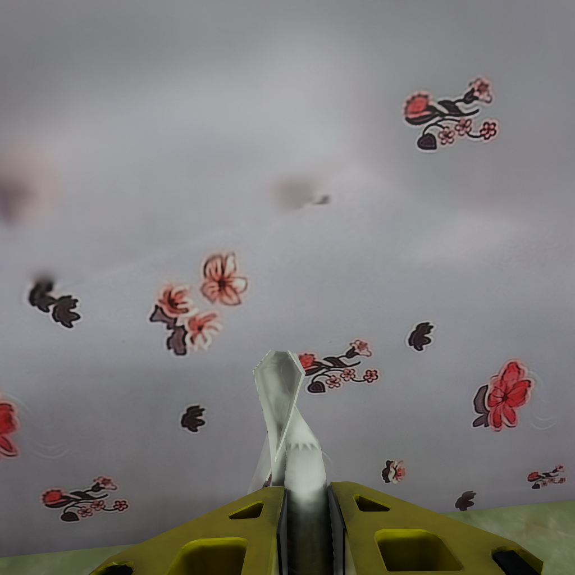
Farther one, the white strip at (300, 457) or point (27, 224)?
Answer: Point (27, 224)
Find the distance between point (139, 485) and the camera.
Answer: ~58.3 centimetres
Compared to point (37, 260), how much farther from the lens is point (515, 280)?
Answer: ~7.3 centimetres
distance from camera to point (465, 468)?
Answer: ~63.8 centimetres
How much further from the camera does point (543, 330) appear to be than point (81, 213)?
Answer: ~11.4 centimetres
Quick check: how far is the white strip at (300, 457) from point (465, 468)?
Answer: ~66.6 centimetres
